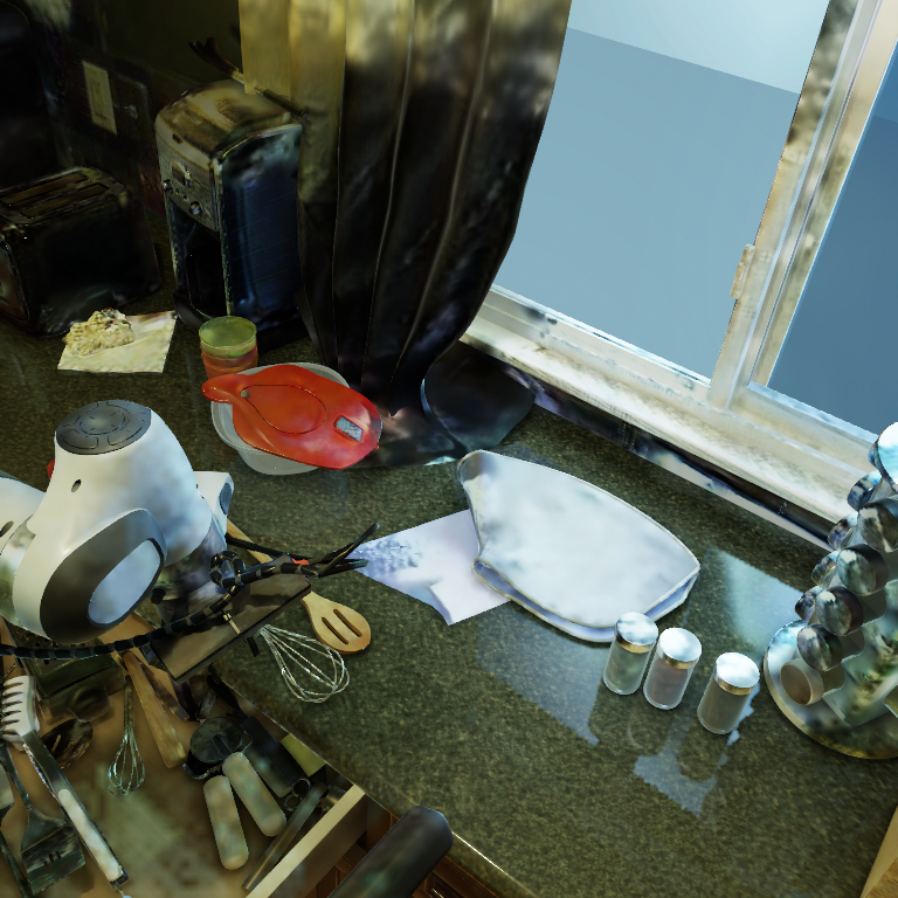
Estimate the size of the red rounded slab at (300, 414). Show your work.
Actual size ≈ 23.6 cm
Edge pixels: (203, 384), (378, 439)
Size in pixels = √((378 - 203)² + (439 - 384)²) = 183 px
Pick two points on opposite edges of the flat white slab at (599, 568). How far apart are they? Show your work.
Actual size ≈ 28.9 cm
Edge pixels: (465, 495), (672, 609)
Size in pixels = √((672 - 465)² + (609 - 495)²) = 236 px
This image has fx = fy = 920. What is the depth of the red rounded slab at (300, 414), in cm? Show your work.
Distance = focal length × actual size / size in pixels = 920 × 23.6 / 183 = 118.6 cm
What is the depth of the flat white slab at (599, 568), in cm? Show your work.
Distance = focal length × actual size / size in pixels = 920 × 28.9 / 236 = 112.7 cm
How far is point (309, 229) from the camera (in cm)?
134.6
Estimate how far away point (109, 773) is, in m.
1.044
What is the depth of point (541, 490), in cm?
120.1
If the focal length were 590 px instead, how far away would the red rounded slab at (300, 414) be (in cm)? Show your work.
Distance = focal length × actual size / size in pixels = 590 × 23.6 / 183 = 76.1 cm
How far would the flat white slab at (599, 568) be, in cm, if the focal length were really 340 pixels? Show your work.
Distance = focal length × actual size / size in pixels = 340 × 28.9 / 236 = 41.6 cm
